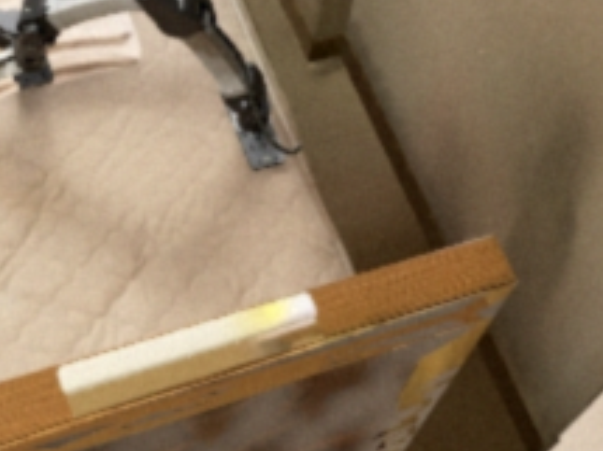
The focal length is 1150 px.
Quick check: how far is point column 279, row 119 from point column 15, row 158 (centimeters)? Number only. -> 51
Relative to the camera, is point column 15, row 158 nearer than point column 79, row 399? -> no
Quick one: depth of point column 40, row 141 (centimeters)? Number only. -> 216
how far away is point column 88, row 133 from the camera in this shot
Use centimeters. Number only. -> 218
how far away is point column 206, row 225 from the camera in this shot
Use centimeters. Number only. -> 212
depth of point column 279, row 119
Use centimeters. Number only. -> 227
